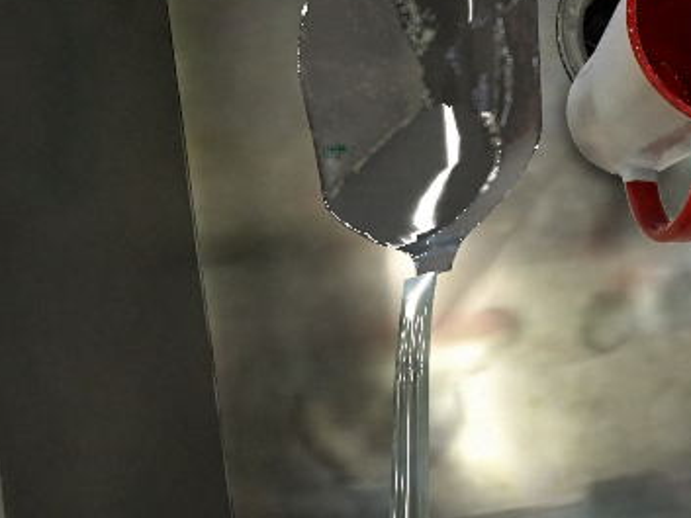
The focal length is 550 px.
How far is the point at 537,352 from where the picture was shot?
0.294 m

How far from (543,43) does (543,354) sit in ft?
0.589

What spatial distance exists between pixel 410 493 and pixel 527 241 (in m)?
0.218

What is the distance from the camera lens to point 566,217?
0.972ft

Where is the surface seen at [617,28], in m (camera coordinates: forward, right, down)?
(0.198, 0.108, -0.091)

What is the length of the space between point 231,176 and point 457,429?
0.613 feet

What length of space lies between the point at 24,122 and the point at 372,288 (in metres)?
0.173

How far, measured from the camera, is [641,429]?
0.282 meters

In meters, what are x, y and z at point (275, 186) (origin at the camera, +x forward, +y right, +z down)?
(0.318, -0.035, -0.041)

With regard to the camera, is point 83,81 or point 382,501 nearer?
point 83,81

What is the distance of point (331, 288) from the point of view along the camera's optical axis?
313mm

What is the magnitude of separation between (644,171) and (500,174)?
0.199 metres

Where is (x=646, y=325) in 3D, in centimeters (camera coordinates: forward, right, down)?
(28.5, 17.0, 3.7)

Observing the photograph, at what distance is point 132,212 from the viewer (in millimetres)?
262

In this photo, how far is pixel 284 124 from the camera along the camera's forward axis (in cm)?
31.9

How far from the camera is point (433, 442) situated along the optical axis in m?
0.301

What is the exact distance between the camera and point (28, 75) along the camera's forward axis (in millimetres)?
210

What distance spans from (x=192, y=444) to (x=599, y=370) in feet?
0.697

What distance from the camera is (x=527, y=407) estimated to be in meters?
0.293
